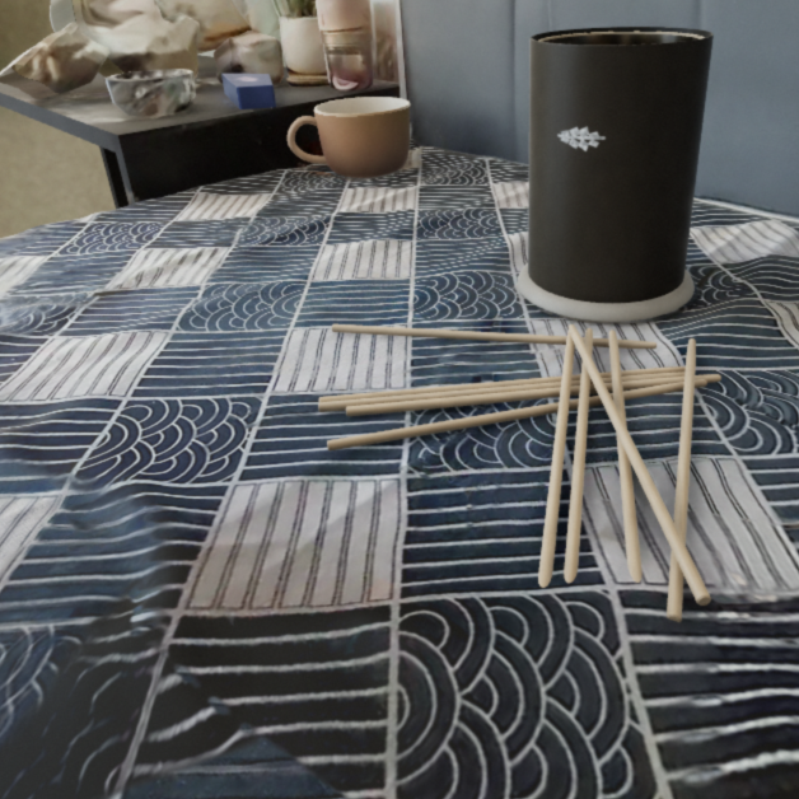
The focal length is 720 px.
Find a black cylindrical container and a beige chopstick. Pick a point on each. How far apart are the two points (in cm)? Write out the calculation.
Black cylindrical container: pixel (622, 132), depth ≈ 41.1 cm
Beige chopstick: pixel (688, 388), depth ≈ 37.0 cm
Gap in the image plane ≈ 14.4 cm
Depth gap = 41.1 - 37.0 = 4.1 cm
Total distance = √(gap in the image plane² + depth gap²) = √(14.4² + 4.1²) = 15.0 cm
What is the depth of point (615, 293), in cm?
45.5
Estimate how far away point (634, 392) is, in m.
0.38
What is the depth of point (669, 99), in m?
0.41
